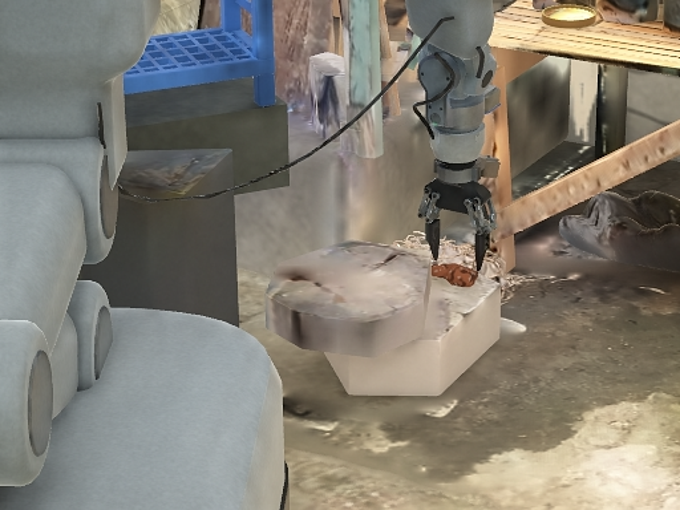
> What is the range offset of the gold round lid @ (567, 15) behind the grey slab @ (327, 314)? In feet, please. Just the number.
1.4
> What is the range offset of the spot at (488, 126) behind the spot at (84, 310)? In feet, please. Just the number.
2.7
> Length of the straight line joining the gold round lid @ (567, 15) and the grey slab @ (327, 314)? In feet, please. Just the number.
2.3
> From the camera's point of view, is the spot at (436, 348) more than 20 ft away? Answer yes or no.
no
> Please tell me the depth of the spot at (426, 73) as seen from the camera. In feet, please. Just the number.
8.7
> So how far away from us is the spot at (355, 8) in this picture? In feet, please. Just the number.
9.3
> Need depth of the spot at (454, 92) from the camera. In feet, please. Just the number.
8.8
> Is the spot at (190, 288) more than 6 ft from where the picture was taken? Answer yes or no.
yes
